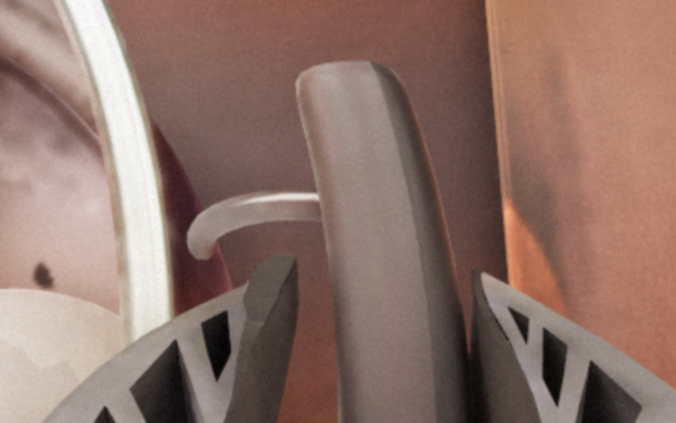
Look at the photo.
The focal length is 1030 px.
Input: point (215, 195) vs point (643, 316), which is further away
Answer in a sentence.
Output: I think point (215, 195).
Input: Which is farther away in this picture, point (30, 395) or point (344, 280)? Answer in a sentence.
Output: I think point (30, 395).
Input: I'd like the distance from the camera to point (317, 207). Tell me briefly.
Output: About 14 cm.
